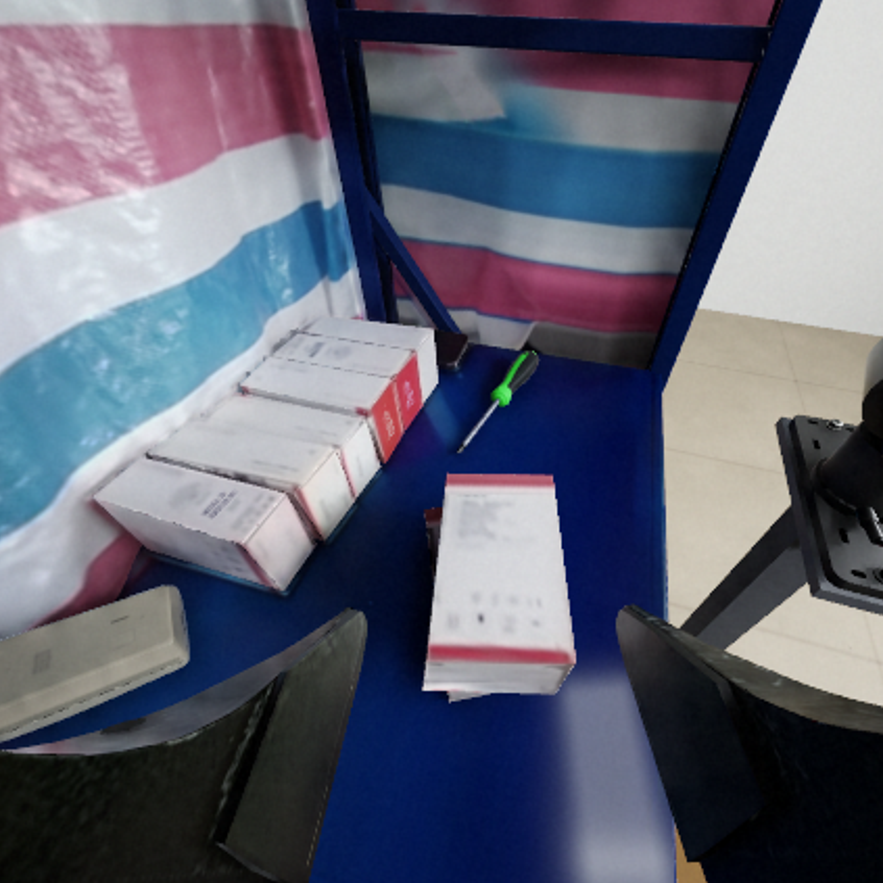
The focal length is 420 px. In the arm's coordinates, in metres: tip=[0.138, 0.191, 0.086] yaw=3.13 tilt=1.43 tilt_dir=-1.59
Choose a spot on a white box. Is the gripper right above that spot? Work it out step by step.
White box: at (491, 550)
Spot straight below the gripper: (481, 725)
Gap right in the picture: about 0.006 m
Gap up in the picture: about 0.069 m
Picture right, in the arm's axes = (cos(yaw), sin(yaw)) = (cos(3.13), sin(3.13)) = (-1.000, 0.012)
Picture up, in the arm's axes = (-sin(yaw), cos(yaw)) = (-0.012, -1.000)
Move = gap right * picture right + gap up * picture up = 0.006 * (-1.000, 0.012) + 0.069 * (-0.012, -1.000) = (-0.007, -0.069) m
Goal = tip + move = (0.138, 0.191) + (-0.007, -0.069) = (0.131, 0.122) m
Length of the move = sqrt((-0.007)^2 + (-0.069)^2) = 0.069 m
Lined up (within 0.02 m)? 0.069 >= 0.02, so no
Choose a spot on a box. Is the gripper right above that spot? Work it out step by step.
Box: at (236, 458)
Spot straight below the gripper: (481, 725)
Gap right in the picture: about -0.181 m
Gap up in the picture: about 0.168 m
Picture right, in the arm's axes = (cos(yaw), sin(yaw)) = (cos(3.13), sin(3.13)) = (-1.000, 0.012)
Picture up, in the arm's axes = (-sin(yaw), cos(yaw)) = (-0.012, -1.000)
Move = gap right * picture right + gap up * picture up = -0.181 * (-1.000, 0.012) + 0.168 * (-0.012, -1.000) = (0.179, -0.170) m
Goal = tip + move = (0.138, 0.191) + (0.179, -0.170) = (0.317, 0.021) m
Length of the move = sqrt(0.179^2 + (-0.170)^2) = 0.247 m
Lined up (within 0.02 m)? 0.247 >= 0.02, so no
